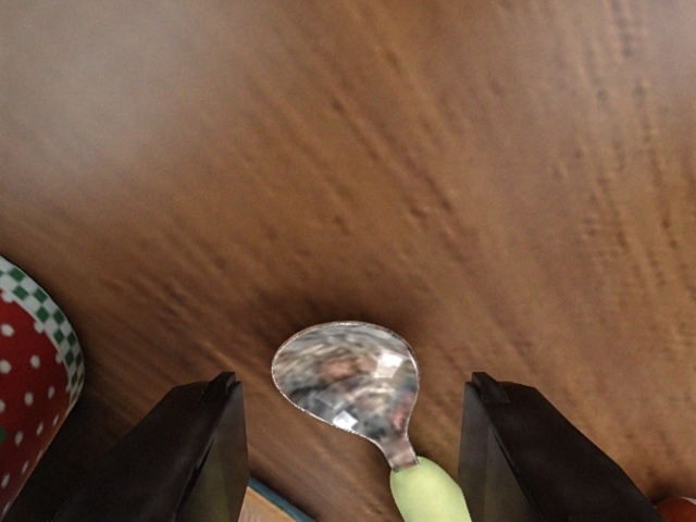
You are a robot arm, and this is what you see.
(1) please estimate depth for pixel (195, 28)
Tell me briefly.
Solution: Approximately 0.084m.
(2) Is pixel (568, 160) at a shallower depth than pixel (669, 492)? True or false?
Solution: True
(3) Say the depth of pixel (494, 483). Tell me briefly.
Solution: I'd say 0.078m.
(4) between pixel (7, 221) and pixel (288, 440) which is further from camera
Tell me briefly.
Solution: Pixel (288, 440) lies farther out.
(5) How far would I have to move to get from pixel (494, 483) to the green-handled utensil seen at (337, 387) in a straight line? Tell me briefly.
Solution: It's about 0.048m.
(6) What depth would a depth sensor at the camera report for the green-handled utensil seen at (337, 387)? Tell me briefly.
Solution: Depth: 0.118m.
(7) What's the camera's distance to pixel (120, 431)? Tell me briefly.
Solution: I'd say 0.133m.
